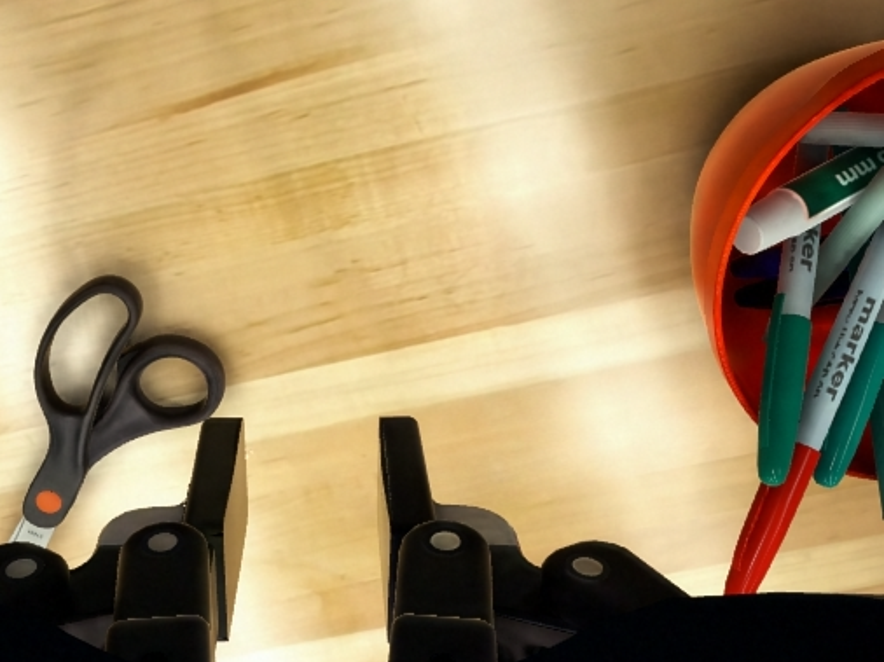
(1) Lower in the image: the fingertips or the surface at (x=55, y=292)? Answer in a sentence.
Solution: The fingertips are lower in the image.
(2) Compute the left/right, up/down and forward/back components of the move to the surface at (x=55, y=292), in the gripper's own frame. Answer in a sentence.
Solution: The gripper should go 100 millimetres to the left, 48 millimetres down and 208 millimetres forward.
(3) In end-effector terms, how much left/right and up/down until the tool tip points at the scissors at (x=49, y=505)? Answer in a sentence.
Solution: The offset is 108 millimetres to the left and 134 millimetres down.
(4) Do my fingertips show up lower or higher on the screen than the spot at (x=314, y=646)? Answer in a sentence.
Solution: In the photo, the fingertips appear higher than the spot at (x=314, y=646).
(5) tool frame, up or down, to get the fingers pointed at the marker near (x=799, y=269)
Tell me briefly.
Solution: It's down in the gripper's frame.
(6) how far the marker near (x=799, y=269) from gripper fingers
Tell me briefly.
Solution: 211 millimetres in a straight line.
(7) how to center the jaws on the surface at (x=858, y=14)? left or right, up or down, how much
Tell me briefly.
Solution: You'd go 183 millimetres to the right and 55 millimetres up.
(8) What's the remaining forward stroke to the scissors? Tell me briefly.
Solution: Still 194 millimetres.
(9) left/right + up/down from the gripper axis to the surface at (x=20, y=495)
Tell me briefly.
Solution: It's 124 millimetres to the left and 139 millimetres down.
